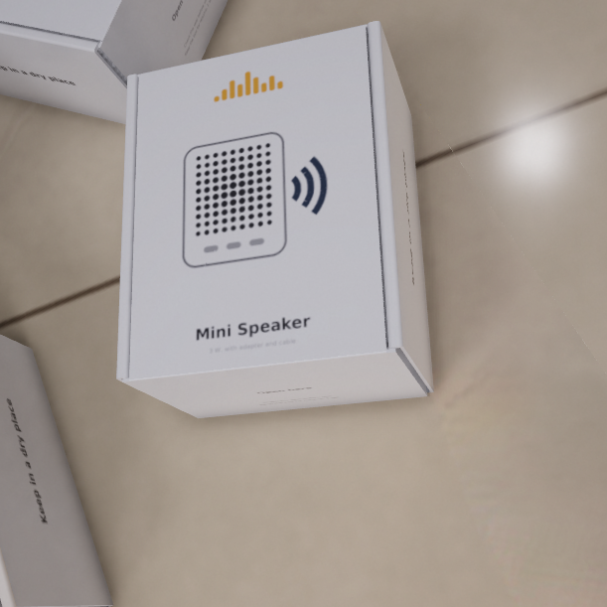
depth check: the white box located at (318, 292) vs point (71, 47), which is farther point (71, 47)
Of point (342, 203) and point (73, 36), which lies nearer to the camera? point (342, 203)
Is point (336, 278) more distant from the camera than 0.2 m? yes
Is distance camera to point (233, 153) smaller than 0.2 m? no
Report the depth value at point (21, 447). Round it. 0.43 m
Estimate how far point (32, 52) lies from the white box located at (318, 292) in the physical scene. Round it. 0.24 m
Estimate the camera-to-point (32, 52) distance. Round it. 0.48 m
